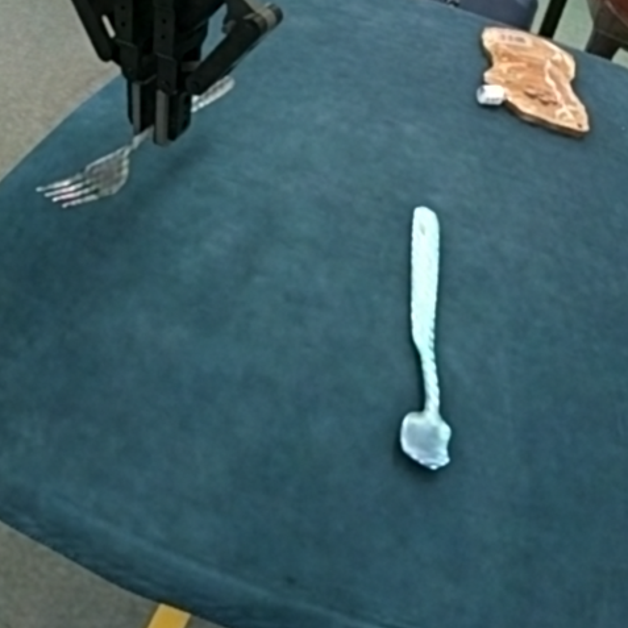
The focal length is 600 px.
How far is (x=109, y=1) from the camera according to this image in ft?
0.916

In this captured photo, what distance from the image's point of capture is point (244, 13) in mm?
248

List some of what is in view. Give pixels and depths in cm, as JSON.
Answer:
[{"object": "orange-brown package", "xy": [528, 67], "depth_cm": 56.4}, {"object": "silver fork", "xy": [94, 178], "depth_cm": 29.8}, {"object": "light blue spoon", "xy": [432, 439], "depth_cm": 29.0}]

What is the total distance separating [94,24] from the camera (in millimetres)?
276

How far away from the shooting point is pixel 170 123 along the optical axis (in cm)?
31.0

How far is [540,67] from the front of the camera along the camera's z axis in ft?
1.845
